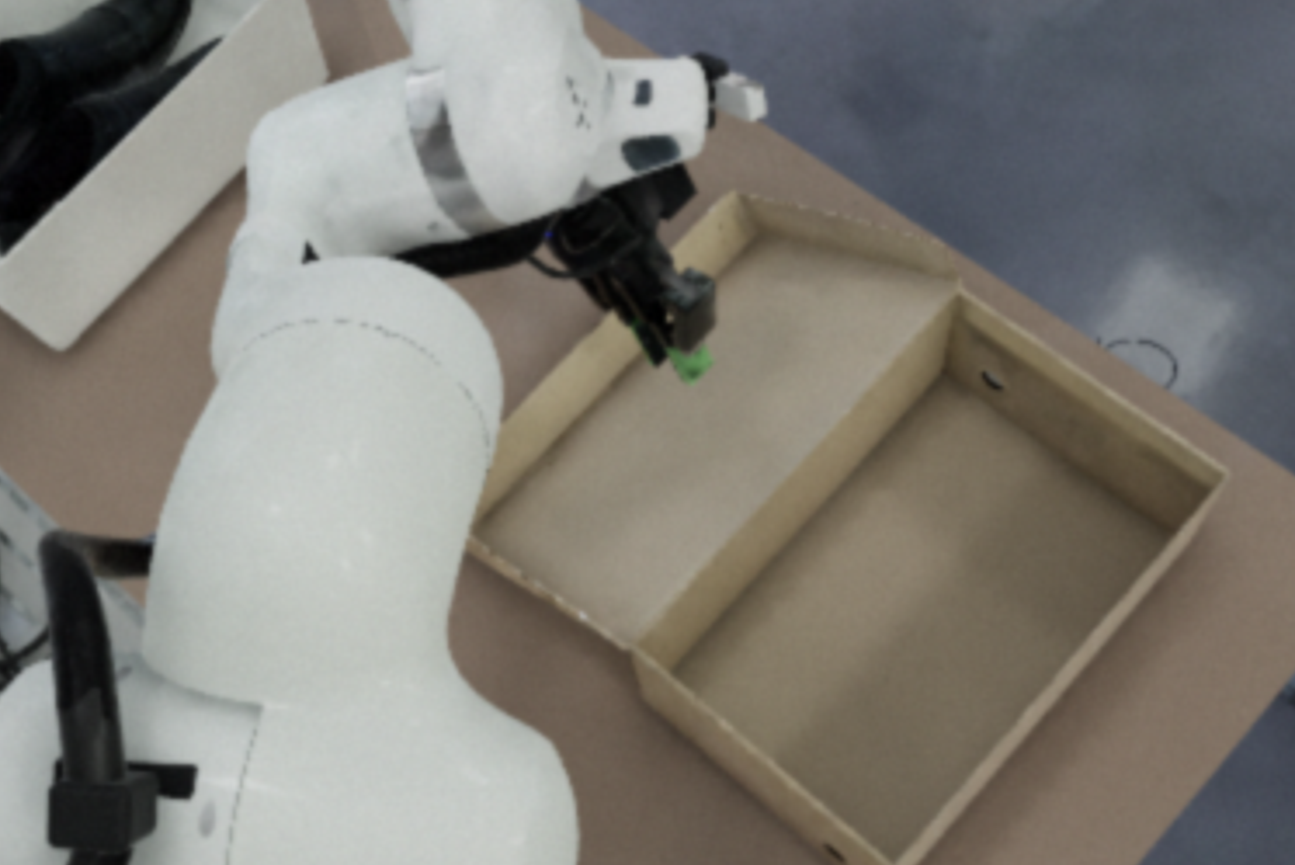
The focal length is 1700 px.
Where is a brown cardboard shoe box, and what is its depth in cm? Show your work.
Location: (942, 585)
Edge pixels: (653, 708), (992, 309)
Size in the image = sqrt((992 - 653)**2 + (708 - 309)**2) = 524 px
Actual size ~ 34.4 cm
Depth = focal length * actual size / size in the image = 1700 * 34.4 / 524 = 111.6 cm
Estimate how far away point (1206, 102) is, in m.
2.261
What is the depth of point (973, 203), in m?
2.252
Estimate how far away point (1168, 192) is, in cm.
221.8
